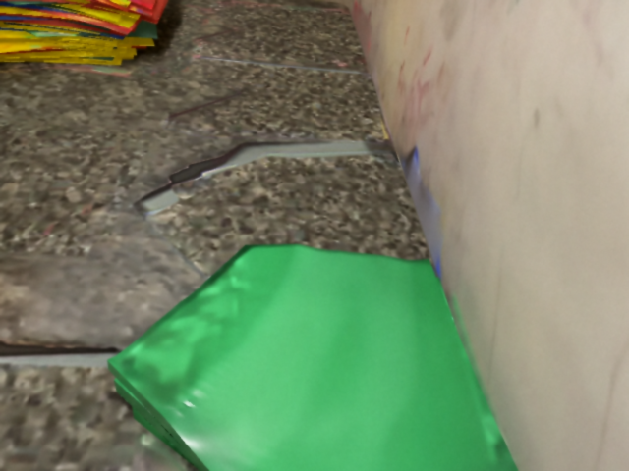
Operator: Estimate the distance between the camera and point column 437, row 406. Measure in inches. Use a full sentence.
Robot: Seen from the camera, point column 437, row 406 lies at a depth of 11.0 inches.
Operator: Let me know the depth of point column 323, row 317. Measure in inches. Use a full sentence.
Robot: The image puts point column 323, row 317 at a depth of 12.3 inches.
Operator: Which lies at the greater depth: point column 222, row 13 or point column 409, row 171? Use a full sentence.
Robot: Of point column 222, row 13 and point column 409, row 171, the one with the larger depth is point column 222, row 13.
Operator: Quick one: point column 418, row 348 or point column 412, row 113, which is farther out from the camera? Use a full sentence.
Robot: Checking point column 412, row 113 against point column 418, row 348, the farther from the camera turns out to be point column 412, row 113.
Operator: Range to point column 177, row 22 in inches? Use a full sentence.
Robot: The range from the camera to point column 177, row 22 is 26.2 inches.
